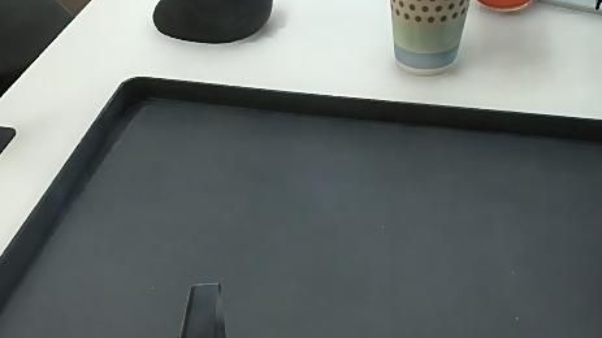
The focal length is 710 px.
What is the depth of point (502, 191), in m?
0.55
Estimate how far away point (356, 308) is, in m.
0.47
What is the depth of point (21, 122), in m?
0.67
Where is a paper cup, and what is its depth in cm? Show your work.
Location: (423, 22)
Edges: (391, 19), (465, 21)
Apparent span = √((465 − 391)² + (21 − 19)²) = 74 px
True span ≈ 6.6 cm
Depth = focal length × true span ÷ apparent span = 710 × 6.6 ÷ 74 = 63.3 cm
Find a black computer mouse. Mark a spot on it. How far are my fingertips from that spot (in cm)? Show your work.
Where the fingertips would meet: pixel (405, 282), depth ≈ 17.0 cm
Black computer mouse: pixel (229, 5), depth ≈ 72.4 cm
Ahead = object depth − fingertip depth = 72.4 − 17.0 = 55.4 cm
Right of the fingertips ≈ -5.8 cm
Down from the fingertips ≈ -24.4 cm
Total distance = √(ahead² + right² + down²) = √(55.4² + (-5.8)² + (-24.4)²) = 60.8 cm
